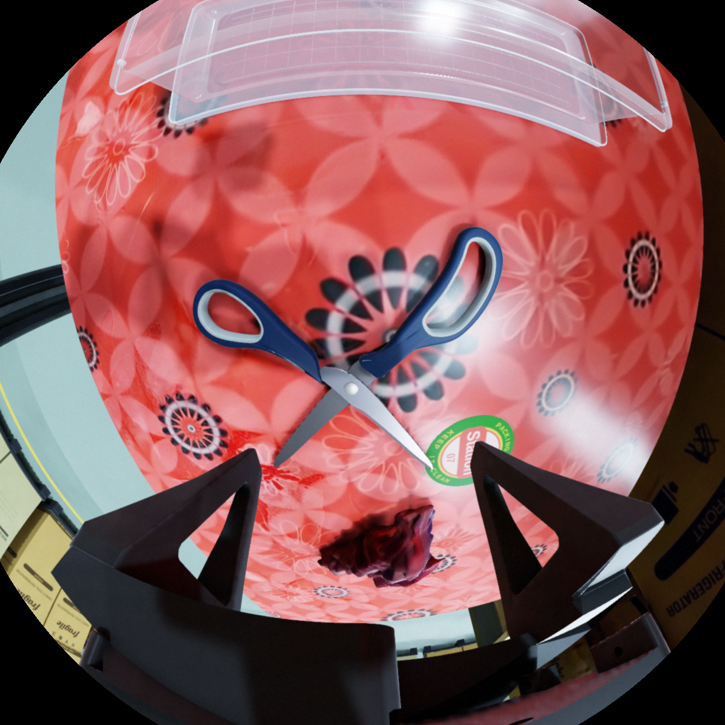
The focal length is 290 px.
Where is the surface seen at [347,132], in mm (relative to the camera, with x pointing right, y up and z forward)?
(-9, 124, 121)

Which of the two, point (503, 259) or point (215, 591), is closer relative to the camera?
point (215, 591)

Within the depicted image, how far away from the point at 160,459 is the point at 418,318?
24.9 centimetres

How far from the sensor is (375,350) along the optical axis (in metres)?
0.170

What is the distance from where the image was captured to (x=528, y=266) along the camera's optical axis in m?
0.151

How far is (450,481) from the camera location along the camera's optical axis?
0.219 meters

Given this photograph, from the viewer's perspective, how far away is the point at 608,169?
0.119m

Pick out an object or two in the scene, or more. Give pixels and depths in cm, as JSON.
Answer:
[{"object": "blue handled scissors", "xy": [359, 393], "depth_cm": 17.4}, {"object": "dark red cloth", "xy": [393, 564], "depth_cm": 19.5}]

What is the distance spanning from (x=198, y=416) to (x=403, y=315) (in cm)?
16.3

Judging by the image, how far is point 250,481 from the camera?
100 mm

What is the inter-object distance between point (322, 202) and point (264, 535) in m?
0.297

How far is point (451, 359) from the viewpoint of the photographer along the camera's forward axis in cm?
17.5

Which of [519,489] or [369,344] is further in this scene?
[369,344]

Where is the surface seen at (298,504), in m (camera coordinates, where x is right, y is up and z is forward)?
(-0.056, -0.124, 0.227)

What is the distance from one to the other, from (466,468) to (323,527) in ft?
0.469

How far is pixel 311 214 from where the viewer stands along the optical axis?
140 millimetres

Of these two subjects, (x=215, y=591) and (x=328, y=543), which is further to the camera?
(x=328, y=543)

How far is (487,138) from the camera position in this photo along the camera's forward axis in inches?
4.74
